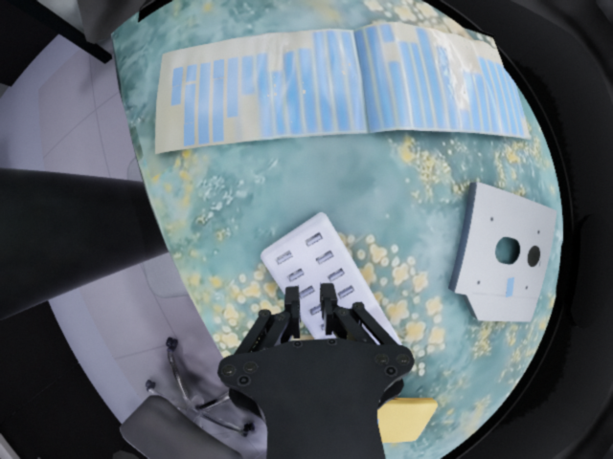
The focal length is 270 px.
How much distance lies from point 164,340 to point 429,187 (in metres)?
1.263

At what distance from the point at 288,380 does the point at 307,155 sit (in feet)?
0.540

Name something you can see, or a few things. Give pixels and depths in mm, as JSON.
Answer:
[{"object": "blue striped paper sheet", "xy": [334, 84], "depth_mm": 202}, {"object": "swivel chair", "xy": [169, 427], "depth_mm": 661}]

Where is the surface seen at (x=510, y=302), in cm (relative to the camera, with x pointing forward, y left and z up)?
(21.0, -20.8, -7.4)

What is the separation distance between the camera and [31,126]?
936 millimetres

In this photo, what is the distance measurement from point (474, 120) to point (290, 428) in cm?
26.4

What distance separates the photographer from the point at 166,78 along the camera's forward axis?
197 millimetres

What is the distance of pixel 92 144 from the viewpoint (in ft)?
3.156

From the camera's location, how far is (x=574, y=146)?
1.0 cm

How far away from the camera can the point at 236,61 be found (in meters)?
0.200

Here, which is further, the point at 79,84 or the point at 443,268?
the point at 79,84

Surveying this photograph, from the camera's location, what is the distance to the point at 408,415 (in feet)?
0.730

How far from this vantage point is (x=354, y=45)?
0.652 feet

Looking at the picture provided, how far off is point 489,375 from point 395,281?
19.1 cm

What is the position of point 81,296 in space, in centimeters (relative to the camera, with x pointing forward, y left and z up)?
(103.2, 118.0, -35.5)

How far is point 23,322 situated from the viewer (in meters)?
0.797

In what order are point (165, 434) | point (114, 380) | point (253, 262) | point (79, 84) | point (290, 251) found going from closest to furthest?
point (290, 251), point (253, 262), point (165, 434), point (79, 84), point (114, 380)

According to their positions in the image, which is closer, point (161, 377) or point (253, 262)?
point (253, 262)
